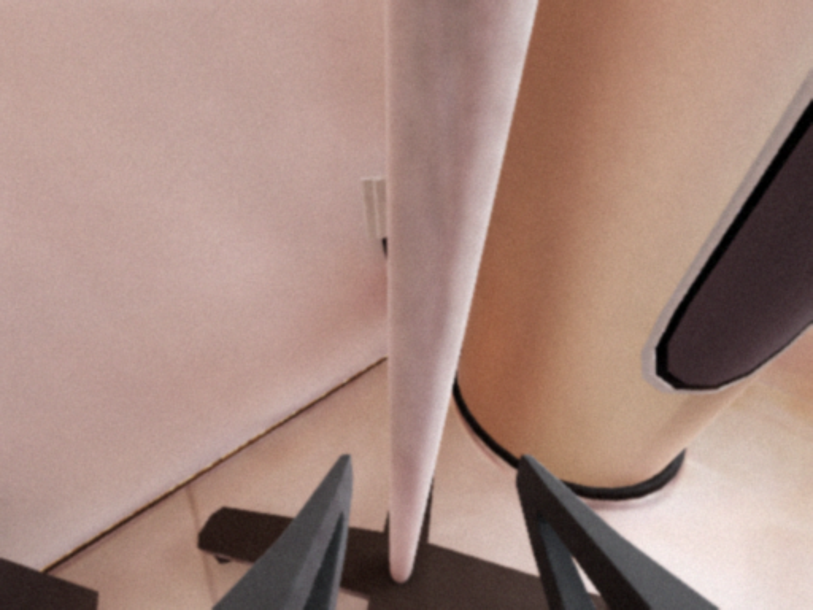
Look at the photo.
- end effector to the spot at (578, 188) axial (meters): 0.174
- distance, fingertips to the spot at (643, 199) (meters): 0.232
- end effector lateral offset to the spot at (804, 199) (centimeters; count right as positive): 22.6
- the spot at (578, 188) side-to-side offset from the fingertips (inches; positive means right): 5.0
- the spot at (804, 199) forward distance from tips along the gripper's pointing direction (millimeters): 109
